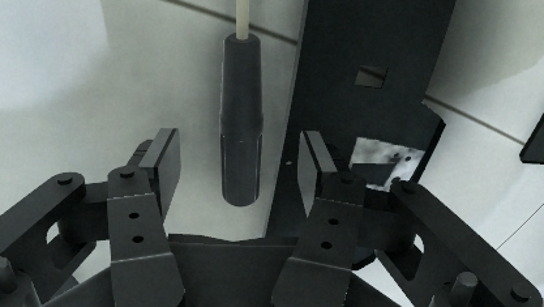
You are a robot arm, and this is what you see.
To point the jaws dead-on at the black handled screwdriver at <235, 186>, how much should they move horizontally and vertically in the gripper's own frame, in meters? 0.002 meters left and 0.019 meters down
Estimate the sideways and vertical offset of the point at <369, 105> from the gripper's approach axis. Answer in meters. 0.057 meters right and 0.016 meters up
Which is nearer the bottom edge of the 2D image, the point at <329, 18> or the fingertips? The fingertips
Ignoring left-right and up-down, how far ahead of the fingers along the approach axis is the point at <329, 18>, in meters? 0.007 meters
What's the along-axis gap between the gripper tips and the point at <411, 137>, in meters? 0.026 meters
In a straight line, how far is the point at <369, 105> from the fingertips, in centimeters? 6.2 centimeters
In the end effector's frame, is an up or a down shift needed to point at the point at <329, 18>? Up
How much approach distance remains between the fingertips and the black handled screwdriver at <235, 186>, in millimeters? 9 millimeters
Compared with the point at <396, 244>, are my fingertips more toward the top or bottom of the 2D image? Top
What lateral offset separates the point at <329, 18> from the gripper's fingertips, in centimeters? 3.4 centimeters right
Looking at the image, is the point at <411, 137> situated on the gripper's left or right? Right
